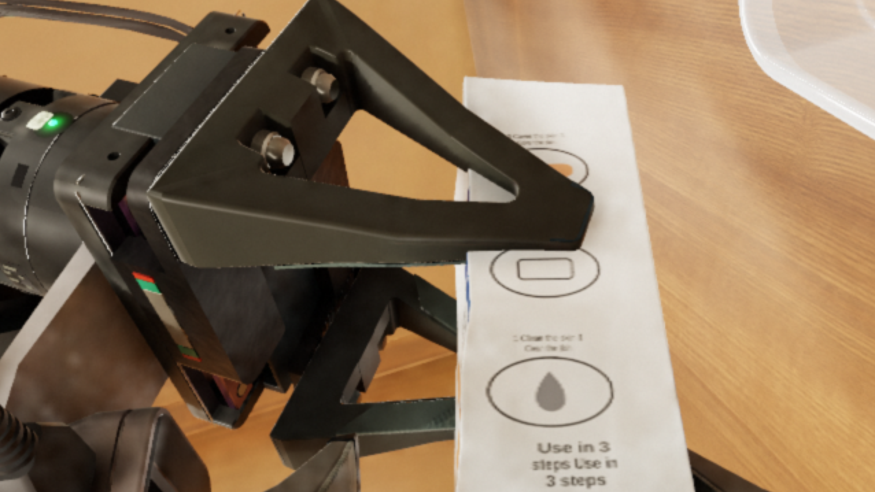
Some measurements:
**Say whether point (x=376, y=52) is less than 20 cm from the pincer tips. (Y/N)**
Y

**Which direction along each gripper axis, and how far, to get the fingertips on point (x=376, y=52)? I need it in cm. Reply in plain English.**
In the end effector's own frame, reaching point (x=376, y=52) takes a move of 2.7 cm to the left, 7.7 cm up and 4.1 cm forward.

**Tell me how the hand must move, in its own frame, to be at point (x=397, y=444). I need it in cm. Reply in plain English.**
Measured from the fingertips in gripper coordinates, point (x=397, y=444) lies 2.5 cm to the left, 2.7 cm down and 4.6 cm forward.

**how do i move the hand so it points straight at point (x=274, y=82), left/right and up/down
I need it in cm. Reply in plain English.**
Correction is 4.7 cm to the left and 7.3 cm up.

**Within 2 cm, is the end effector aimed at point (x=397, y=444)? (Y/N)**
N

